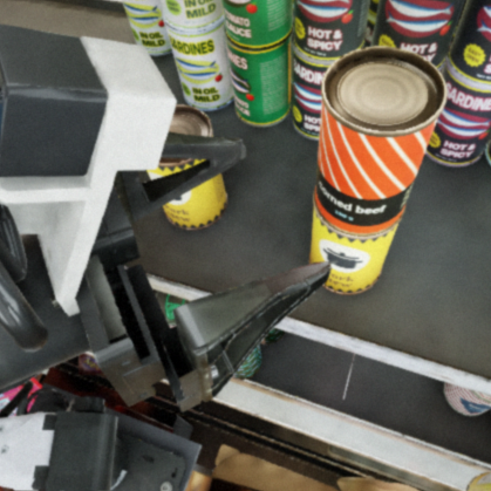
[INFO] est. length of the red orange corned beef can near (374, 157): 0.099 metres.
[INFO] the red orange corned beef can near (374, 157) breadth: 0.050 metres.
